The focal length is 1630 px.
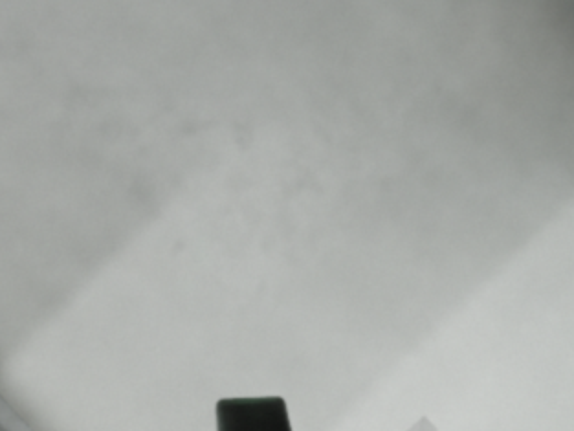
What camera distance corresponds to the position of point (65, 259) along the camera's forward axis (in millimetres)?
1151

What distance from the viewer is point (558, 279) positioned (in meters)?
1.111

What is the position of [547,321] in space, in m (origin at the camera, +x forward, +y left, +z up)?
(1.112, -0.176, -0.072)

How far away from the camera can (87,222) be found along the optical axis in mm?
1148

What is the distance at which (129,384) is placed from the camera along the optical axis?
114.8cm

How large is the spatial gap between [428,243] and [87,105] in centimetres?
25.8

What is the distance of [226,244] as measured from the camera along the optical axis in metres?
1.137

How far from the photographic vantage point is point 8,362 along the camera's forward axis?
1158 mm

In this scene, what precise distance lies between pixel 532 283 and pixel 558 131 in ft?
0.342

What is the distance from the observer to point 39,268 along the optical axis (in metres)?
1.153

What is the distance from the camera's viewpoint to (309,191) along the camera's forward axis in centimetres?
112.9

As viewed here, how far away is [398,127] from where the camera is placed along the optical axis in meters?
1.120

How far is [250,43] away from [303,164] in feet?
0.301

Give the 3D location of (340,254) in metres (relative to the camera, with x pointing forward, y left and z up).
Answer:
(1.128, -0.037, -0.027)

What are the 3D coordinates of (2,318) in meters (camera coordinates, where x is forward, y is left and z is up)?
(1.157, 0.204, -0.074)
